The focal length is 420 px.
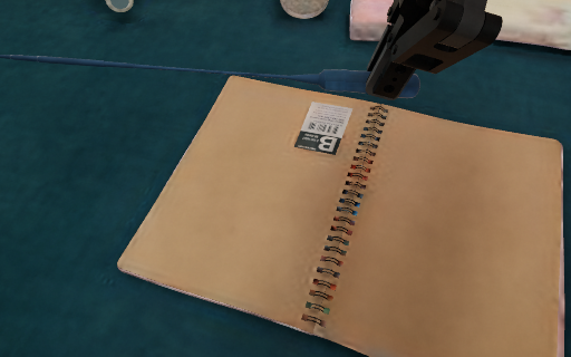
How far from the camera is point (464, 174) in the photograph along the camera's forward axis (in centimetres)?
32.9

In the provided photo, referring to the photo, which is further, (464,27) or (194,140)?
(194,140)

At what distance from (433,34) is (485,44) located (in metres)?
0.021

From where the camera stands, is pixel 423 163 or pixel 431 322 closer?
pixel 431 322

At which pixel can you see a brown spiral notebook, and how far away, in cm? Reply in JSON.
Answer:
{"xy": [346, 193], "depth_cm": 32.2}

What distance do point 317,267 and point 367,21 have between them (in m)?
0.264

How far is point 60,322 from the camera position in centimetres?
28.6

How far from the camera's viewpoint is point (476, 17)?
16.3 cm

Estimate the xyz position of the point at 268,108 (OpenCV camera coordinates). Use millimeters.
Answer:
(-16, -64, 385)

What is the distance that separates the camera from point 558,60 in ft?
1.327

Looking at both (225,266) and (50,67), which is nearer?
(225,266)

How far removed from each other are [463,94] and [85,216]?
346 millimetres

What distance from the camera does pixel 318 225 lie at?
0.308 m

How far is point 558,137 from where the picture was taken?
1.150 ft

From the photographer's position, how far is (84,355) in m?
0.272

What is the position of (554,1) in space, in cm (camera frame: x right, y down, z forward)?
(26.4, -17.3, 40.9)

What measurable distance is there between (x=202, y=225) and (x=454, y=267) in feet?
0.601

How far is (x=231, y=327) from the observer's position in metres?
0.277
